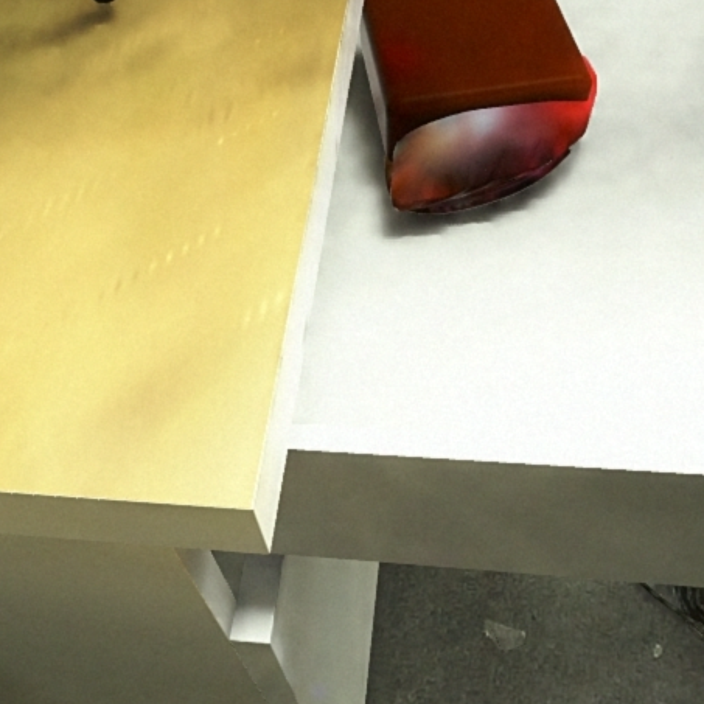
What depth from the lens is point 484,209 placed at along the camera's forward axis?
0.46 meters

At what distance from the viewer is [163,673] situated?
0.40 meters

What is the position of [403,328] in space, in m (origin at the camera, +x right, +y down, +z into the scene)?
(0.025, -0.011, 0.409)

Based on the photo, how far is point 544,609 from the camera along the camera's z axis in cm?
106.6

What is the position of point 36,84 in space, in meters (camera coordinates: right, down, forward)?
(-0.116, -0.097, 0.308)

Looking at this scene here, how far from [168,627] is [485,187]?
273 millimetres

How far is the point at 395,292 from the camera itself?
424 millimetres

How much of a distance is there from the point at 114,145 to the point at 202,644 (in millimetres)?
207

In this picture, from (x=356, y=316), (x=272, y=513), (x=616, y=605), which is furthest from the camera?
(x=616, y=605)

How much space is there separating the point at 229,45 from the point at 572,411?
0.691ft

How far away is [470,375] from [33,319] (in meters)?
0.21

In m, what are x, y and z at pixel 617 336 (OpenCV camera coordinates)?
(0.128, -0.007, 0.398)

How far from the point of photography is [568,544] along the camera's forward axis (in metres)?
0.31

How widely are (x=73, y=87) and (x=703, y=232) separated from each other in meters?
0.31

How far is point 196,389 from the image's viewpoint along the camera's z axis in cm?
21.9

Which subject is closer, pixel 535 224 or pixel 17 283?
pixel 17 283

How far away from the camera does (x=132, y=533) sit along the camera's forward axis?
0.710 feet

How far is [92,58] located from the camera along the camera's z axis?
12.42 inches

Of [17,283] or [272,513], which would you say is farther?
[17,283]

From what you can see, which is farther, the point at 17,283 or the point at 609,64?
the point at 609,64

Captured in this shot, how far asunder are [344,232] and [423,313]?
2.81 inches

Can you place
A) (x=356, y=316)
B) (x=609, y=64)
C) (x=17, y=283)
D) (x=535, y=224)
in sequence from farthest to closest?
(x=609, y=64) → (x=535, y=224) → (x=356, y=316) → (x=17, y=283)

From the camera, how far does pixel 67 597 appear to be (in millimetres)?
313
